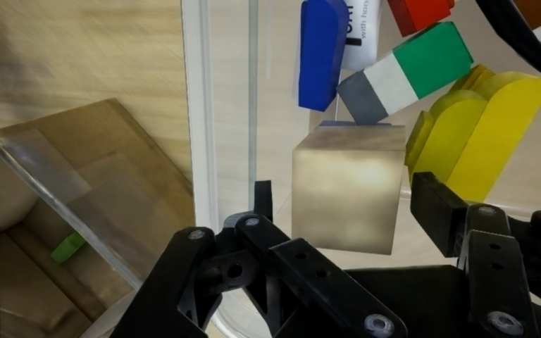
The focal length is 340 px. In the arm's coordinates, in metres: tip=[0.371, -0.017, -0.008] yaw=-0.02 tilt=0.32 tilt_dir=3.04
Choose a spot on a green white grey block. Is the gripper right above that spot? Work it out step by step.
Green white grey block: pixel (430, 72)
Spot straight below the gripper: (350, 154)
Error right in the picture ~ 0.041 m
Error up in the picture ~ 0.046 m
Picture right, in the arm's axes = (cos(yaw), sin(yaw)) = (cos(-0.02), sin(-0.02)) = (1.000, -0.020)
Picture up, in the arm's axes = (-sin(yaw), cos(yaw)) = (0.020, 1.000)
Move = error right * picture right + error up * picture up = 0.041 * (1.000, -0.020) + 0.046 * (0.020, 1.000) = (0.042, 0.045) m
New position = tip + move = (0.371, -0.017) + (0.042, 0.045) = (0.413, 0.028) m
Length of the move = sqrt(0.042**2 + 0.045**2) = 0.062 m
Lined up (within 0.02 m)? 0.062 >= 0.02, so no
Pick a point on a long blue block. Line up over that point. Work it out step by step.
Long blue block: pixel (320, 26)
Spot straight below the gripper: (350, 154)
Error right in the picture ~ -0.019 m
Error up in the picture ~ 0.074 m
Picture right, in the arm's axes = (cos(yaw), sin(yaw)) = (cos(-0.02), sin(-0.02)) = (1.000, -0.020)
Picture up, in the arm's axes = (-sin(yaw), cos(yaw)) = (0.020, 1.000)
Move = error right * picture right + error up * picture up = -0.019 * (1.000, -0.020) + 0.074 * (0.020, 1.000) = (-0.018, 0.074) m
New position = tip + move = (0.371, -0.017) + (-0.018, 0.074) = (0.353, 0.057) m
Length of the move = sqrt((-0.018)**2 + 0.074**2) = 0.076 m
Lined up before the move (within 0.02 m)? 0.076 >= 0.02, so no
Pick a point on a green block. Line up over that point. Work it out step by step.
Green block: pixel (63, 250)
Spot straight below the gripper: (350, 154)
Error right in the picture ~ -0.318 m
Error up in the picture ~ -0.143 m
Picture right, in the arm's axes = (cos(yaw), sin(yaw)) = (cos(-0.02), sin(-0.02)) = (1.000, -0.020)
Picture up, in the arm's axes = (-sin(yaw), cos(yaw)) = (0.020, 1.000)
Move = error right * picture right + error up * picture up = -0.318 * (1.000, -0.020) + (-0.143) * (0.020, 1.000) = (-0.321, -0.137) m
New position = tip + move = (0.371, -0.017) + (-0.321, -0.137) = (0.050, -0.154) m
Length of the move = sqrt((-0.321)**2 + (-0.137)**2) = 0.349 m
Lined up before the move (within 0.02 m)? 0.349 >= 0.02, so no
